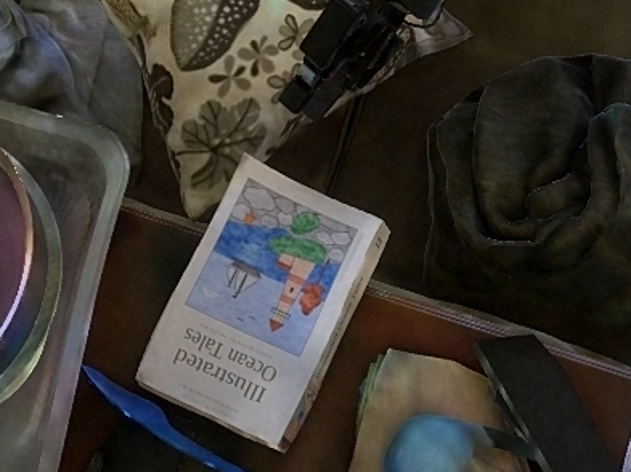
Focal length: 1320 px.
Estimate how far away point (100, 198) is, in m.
1.04
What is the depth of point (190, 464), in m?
1.01
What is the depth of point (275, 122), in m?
1.64
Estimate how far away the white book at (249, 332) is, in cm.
104.7
